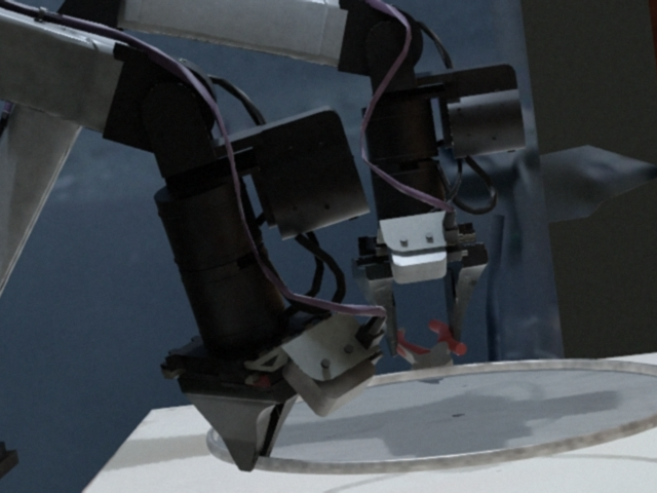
checking depth order, the point at (24, 81) or the red handled slip joint pliers seen at (409, 351) nearer the camera? Use a full sentence.

Weighing the point at (24, 81) against the red handled slip joint pliers seen at (409, 351) for camera distance, the nearer is the point at (24, 81).

depth from camera for the large round disc seen at (461, 424)
(in feet) Use a full sentence.

In camera coordinates, the large round disc seen at (461, 424) has a depth of 5.4 ft.

Depth estimate for the point at (317, 213), please. (in feet) Use a full sentence.

In this image, the depth of the point at (317, 213) is roughly 4.9 ft.

Kindly provide the distance between the large round disc seen at (461, 424) and the red handled slip joint pliers seen at (409, 351). (in feet) Use a full sentence.

A string stretched from the large round disc seen at (461, 424) to the red handled slip joint pliers seen at (409, 351) would measure 0.9 ft.

